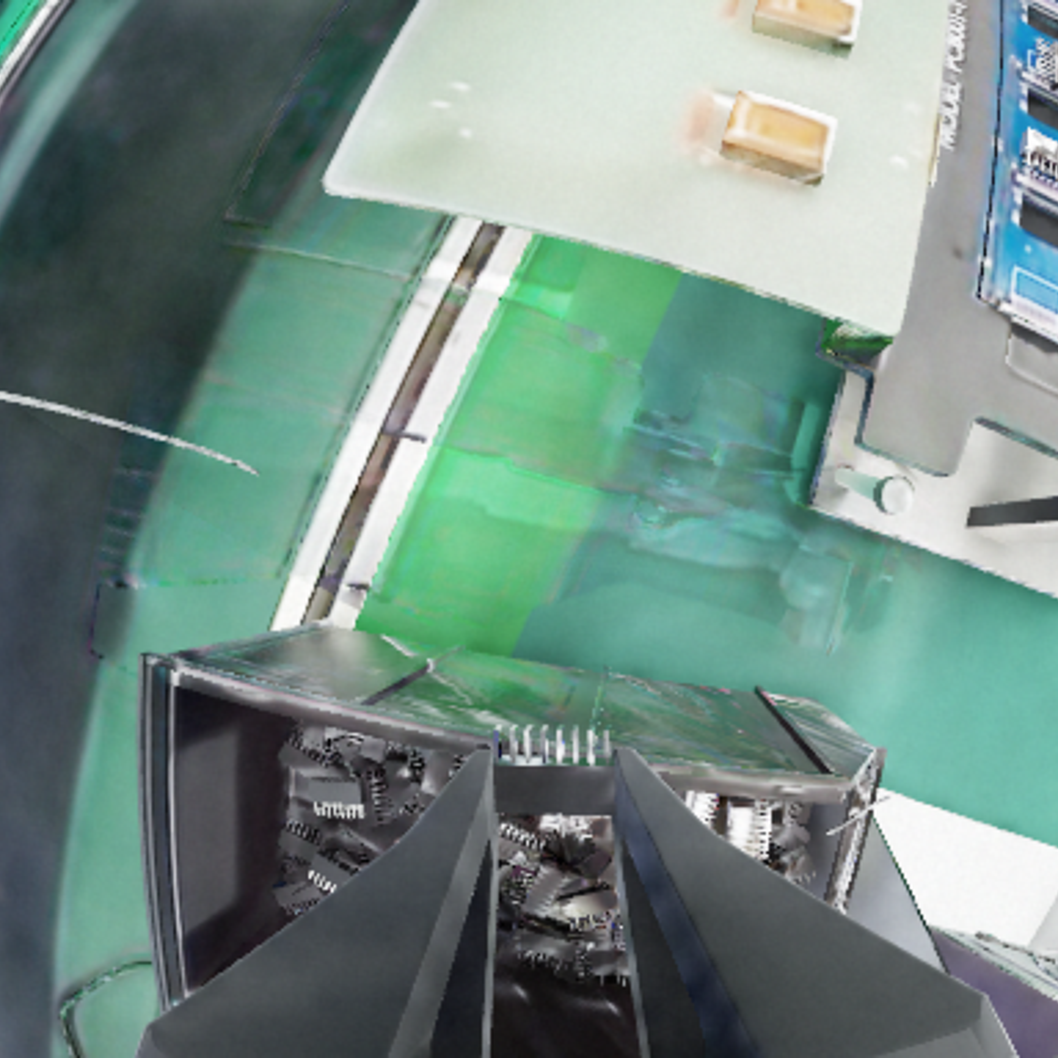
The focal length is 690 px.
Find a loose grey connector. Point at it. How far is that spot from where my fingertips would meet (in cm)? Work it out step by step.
Where the fingertips would meet: pixel (553, 777), depth ≈ 11.0 cm
Loose grey connector: pixel (555, 789), depth ≈ 10.5 cm
Forward = object depth - fingertip depth = 10.5 - 11.0 = -0.5 cm
Right of the fingertips ≈ 0.1 cm
Down from the fingertips ≈ 0.0 cm
Distance = √(forward² + right² + down²) = √((-0.5)² + 0.1² + 0.0²) = 0.5 cm
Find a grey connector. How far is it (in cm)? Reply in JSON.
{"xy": [318, 786], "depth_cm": 22.5}
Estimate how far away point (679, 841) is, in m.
0.072
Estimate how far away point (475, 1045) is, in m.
0.074
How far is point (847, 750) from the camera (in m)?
0.189
